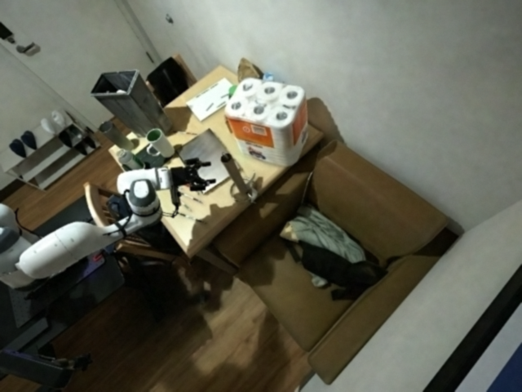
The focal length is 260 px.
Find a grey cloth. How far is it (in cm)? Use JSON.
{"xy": [314, 223], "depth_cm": 134.3}
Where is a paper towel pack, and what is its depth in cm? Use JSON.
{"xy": [257, 124], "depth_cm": 106.1}
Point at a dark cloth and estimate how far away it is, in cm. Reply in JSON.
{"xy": [370, 273], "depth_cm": 116.0}
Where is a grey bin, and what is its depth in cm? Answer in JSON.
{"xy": [142, 121], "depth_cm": 138.5}
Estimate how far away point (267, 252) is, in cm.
141.8
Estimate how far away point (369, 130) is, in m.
1.05
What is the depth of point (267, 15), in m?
1.03
